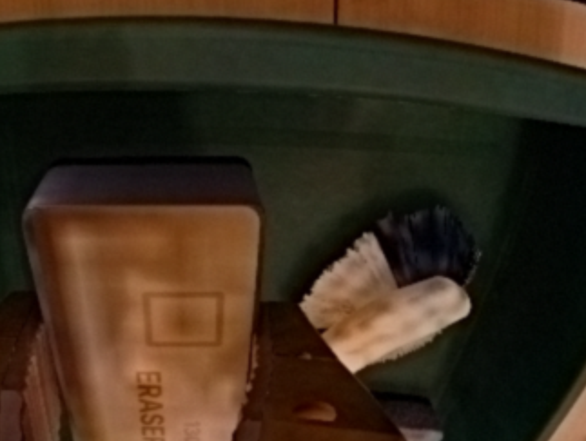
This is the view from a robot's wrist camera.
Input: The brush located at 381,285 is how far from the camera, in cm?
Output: 19.5 cm
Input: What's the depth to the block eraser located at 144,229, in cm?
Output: 10.3 cm
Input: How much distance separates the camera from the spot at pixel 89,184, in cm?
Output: 10.8 cm
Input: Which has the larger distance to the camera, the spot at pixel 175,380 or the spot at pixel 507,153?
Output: the spot at pixel 507,153
